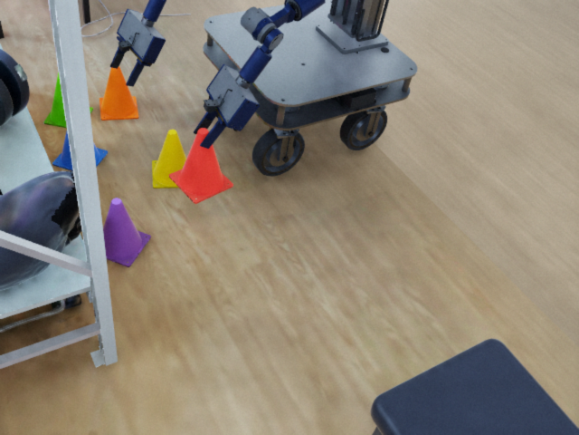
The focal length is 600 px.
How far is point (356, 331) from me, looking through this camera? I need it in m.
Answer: around 1.6 meters
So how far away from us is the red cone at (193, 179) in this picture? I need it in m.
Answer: around 1.6 meters
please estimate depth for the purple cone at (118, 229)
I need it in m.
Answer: around 1.6 meters
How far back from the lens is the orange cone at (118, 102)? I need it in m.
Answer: around 2.1 meters
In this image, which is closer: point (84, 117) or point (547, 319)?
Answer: point (84, 117)
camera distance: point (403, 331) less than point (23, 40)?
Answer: yes
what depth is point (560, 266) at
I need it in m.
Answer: around 1.9 meters
